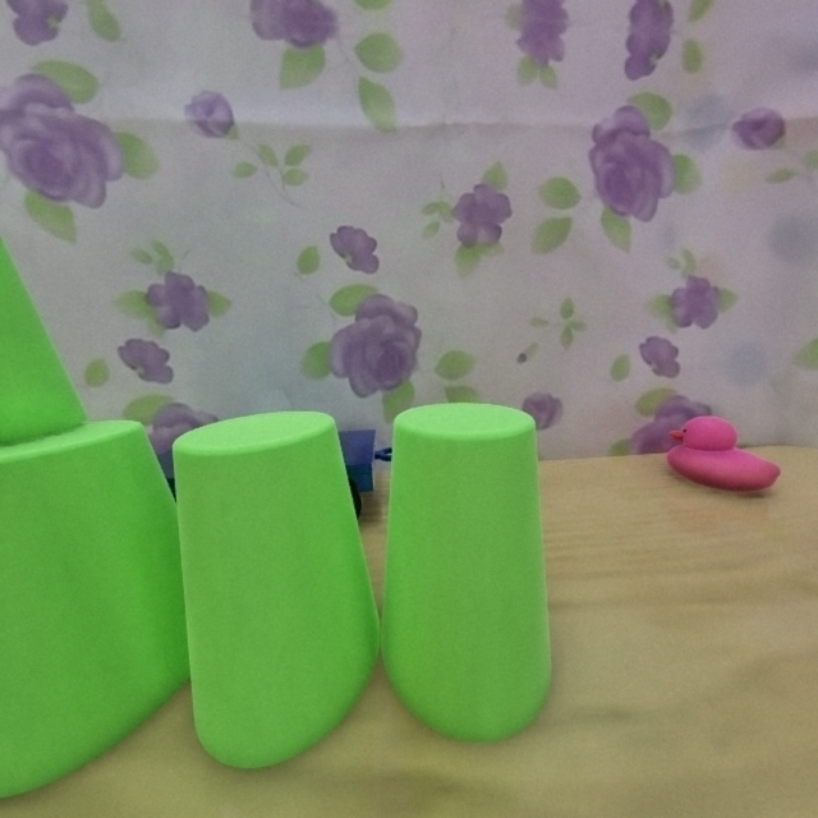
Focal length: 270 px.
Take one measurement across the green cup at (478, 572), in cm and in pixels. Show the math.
Actual span ~ 4.8 cm
Edges: (385, 572), (545, 572)
Apparent span = 545 - 385 = 160 px
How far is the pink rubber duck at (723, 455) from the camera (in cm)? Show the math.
Actual span ~ 4.4 cm
Edges: (713, 488), (733, 428)
Apparent span = sqrt((733 - 713)**2 + (488 - 428)**2) = 63 px
Distance = focal length * actual span / apparent span = 270 * 4.4 / 63 = 18.9 cm
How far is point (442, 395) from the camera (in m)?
0.247
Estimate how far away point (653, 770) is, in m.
0.069
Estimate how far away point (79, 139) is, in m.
0.204
